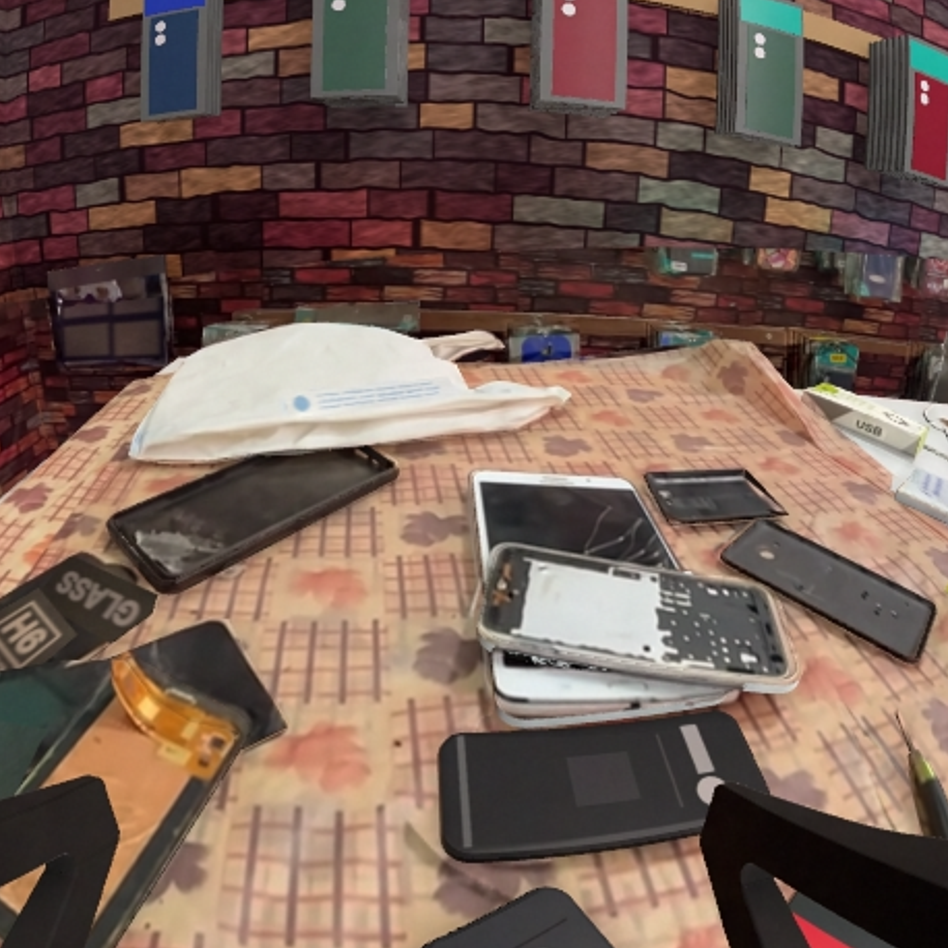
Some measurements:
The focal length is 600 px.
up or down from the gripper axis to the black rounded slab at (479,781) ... Down
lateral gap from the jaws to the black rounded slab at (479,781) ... 2.1 centimetres to the right
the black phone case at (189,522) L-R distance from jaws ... 13.4 centimetres to the left
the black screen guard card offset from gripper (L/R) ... 19.1 centimetres to the left
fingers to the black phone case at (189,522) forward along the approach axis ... 24.9 centimetres
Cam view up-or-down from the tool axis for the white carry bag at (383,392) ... Up
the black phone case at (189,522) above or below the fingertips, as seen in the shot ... Above
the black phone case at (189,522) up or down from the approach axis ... Down
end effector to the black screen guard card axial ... 14.6 centimetres
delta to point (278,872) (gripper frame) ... 4.3 centimetres to the left, 8.2 centimetres down, 6.3 centimetres forward
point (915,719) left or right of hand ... Right
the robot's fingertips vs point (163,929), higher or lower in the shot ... Higher
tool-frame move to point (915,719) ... 22.3 centimetres to the right, 7.6 centimetres down, 9.6 centimetres forward
